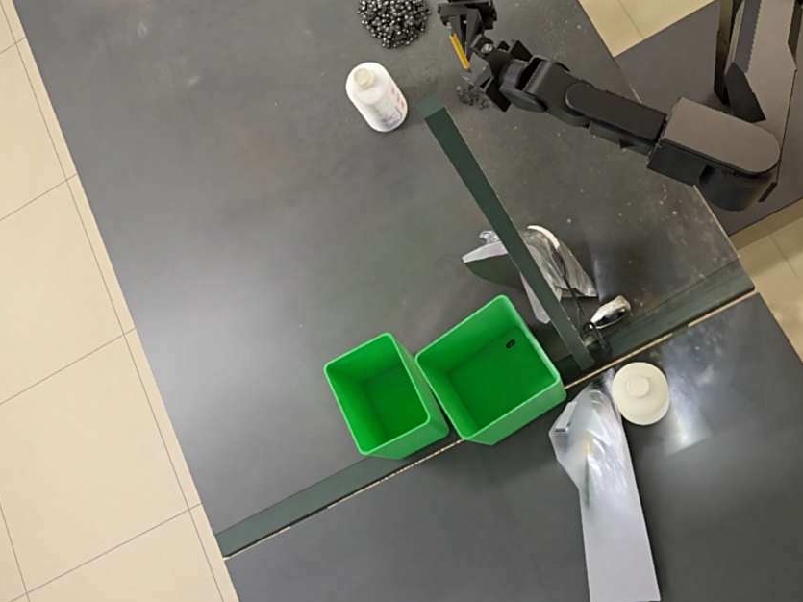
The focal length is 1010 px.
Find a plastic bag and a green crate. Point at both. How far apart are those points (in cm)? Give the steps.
Plastic bag: at (596, 465), depth ~ 182.9 cm
Green crate: at (465, 363), depth ~ 203.1 cm
Gap in the image plane ~ 27.3 cm
Depth gap = 203.1 - 182.9 = 20.2 cm
Distance = sqrt(gap in the image plane**2 + depth gap**2) = sqrt(27.3**2 + 20.2**2) = 34.0 cm
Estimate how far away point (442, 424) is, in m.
1.955
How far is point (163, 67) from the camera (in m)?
2.434
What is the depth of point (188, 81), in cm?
240.3
